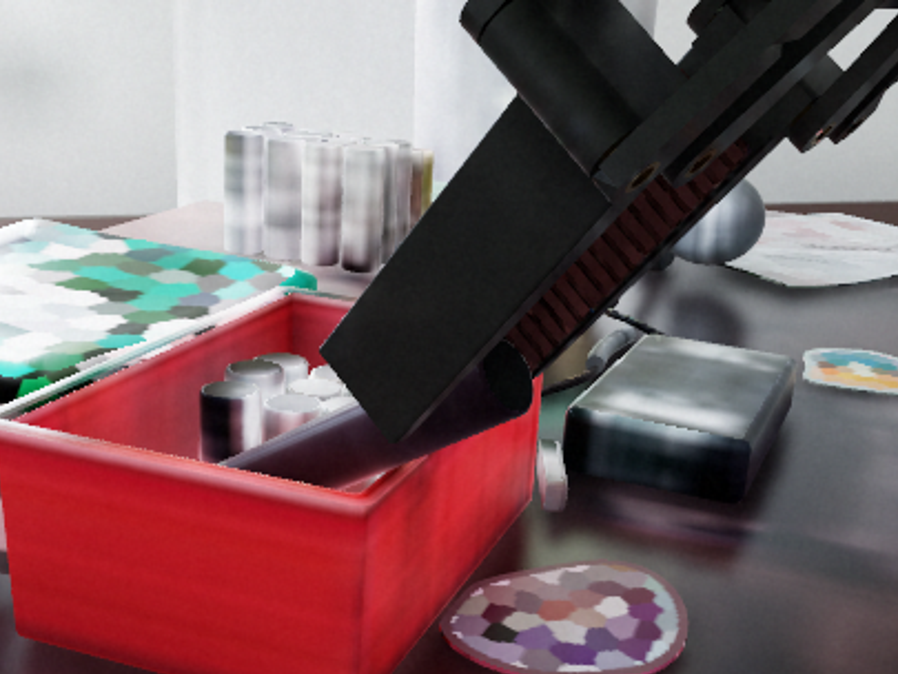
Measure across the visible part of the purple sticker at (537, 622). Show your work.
Actual size ≈ 6.4 cm
Edges: (439, 627), (687, 616)
Apparent size = √((687 - 439)² + (627 - 616)²) = 248 px
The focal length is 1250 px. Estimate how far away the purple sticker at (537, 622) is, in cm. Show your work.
Depth = focal length × actual size / apparent size = 1250 × 6.4 / 248 = 32.3 cm
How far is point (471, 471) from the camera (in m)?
0.318
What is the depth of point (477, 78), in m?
0.767
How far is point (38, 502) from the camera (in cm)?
27.2
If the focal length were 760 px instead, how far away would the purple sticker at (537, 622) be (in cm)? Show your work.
Depth = focal length × actual size / apparent size = 760 × 6.4 / 248 = 19.6 cm
